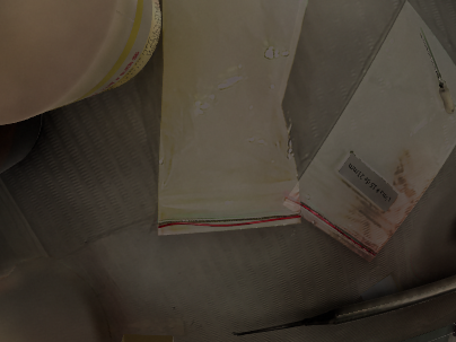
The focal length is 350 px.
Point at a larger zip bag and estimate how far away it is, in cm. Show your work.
Position in the image: (231, 103)
Edge pixels: (161, 96), (283, 98)
Size in pixels = √((283 - 161)² + (98 - 96)²) = 122 px
True size ≈ 3.9 cm
Depth = focal length × true size / size in pixels = 350 × 3.9 / 122 = 11.2 cm
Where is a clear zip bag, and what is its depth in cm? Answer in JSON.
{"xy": [361, 181], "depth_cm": 11.7}
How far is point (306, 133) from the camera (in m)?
0.115
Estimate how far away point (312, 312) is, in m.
0.140
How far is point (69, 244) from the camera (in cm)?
13.2
